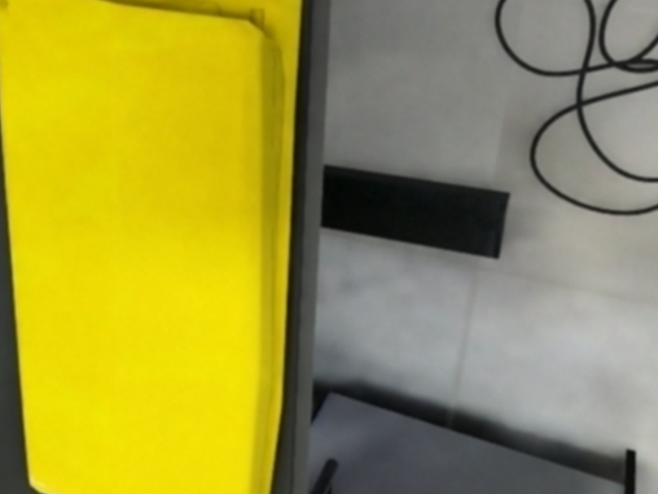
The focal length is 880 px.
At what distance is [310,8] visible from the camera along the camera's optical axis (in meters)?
0.212

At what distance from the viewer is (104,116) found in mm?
221

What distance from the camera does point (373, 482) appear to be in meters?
0.948

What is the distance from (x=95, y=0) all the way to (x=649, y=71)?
0.764 meters

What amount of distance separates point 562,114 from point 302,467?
0.706 meters

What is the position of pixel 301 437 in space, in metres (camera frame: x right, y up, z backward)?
(-0.009, -0.059, -0.275)

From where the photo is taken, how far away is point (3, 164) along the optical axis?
0.849ft

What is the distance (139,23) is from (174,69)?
0.014 meters

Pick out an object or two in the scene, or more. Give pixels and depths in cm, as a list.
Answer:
- yellow cloth [179, 64]: 21.1 cm

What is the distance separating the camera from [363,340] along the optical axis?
1.109m

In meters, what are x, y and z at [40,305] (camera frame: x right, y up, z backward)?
(-0.089, -0.018, -0.263)

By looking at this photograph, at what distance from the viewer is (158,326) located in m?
0.244

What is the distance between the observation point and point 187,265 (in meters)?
0.234

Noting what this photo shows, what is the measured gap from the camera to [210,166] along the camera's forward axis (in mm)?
222
